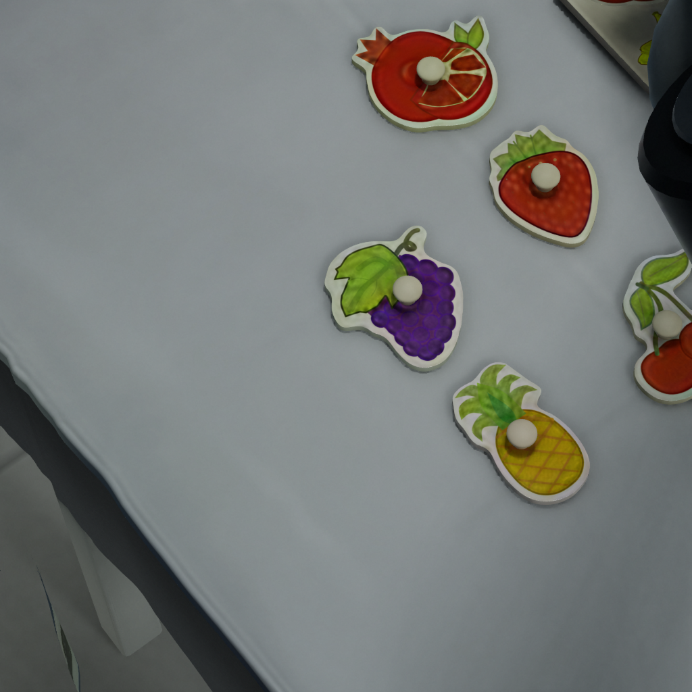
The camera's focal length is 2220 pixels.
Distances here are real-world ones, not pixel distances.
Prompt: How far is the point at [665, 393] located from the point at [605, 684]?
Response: Around 13.2 centimetres

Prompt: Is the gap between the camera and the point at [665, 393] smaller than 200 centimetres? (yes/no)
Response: Yes

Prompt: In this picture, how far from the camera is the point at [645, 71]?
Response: Around 101.9 centimetres

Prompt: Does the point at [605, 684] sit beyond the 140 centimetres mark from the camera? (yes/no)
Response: No

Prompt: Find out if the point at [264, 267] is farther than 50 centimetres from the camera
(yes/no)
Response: Yes

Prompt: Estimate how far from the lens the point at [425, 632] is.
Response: Around 91.2 centimetres

